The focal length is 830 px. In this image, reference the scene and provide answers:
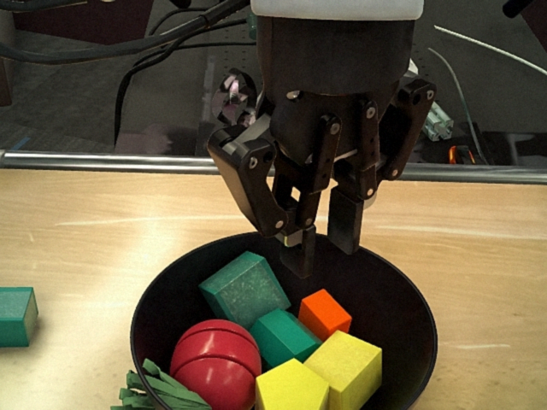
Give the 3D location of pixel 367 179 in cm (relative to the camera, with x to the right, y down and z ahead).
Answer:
(5.1, -1.4, 45.0)

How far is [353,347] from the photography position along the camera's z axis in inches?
18.88

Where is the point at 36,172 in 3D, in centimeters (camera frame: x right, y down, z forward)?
(-20.0, -2.8, 69.6)

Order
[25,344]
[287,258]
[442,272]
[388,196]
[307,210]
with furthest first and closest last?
[388,196], [442,272], [25,344], [287,258], [307,210]

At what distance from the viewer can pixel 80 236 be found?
0.628m

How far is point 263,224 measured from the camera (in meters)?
0.414

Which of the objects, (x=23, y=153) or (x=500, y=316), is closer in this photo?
(x=500, y=316)

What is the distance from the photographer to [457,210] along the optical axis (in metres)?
0.661

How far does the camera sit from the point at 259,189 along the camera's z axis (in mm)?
400

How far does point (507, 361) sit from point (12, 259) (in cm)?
35.5

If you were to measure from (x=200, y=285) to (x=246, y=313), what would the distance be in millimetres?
35

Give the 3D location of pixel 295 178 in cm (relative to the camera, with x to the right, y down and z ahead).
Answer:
(1.1, -1.3, 42.7)

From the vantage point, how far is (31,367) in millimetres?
521

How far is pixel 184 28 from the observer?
1.117 feet

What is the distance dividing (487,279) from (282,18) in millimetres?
308

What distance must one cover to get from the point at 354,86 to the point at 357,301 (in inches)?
7.56

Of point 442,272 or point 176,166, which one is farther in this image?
point 176,166

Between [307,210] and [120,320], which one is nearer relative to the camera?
[307,210]

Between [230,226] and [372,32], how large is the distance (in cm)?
30.5

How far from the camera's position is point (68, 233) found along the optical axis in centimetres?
63.0

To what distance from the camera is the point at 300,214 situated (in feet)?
1.413

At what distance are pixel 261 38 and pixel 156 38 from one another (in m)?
0.066

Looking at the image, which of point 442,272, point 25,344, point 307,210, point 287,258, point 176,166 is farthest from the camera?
point 176,166
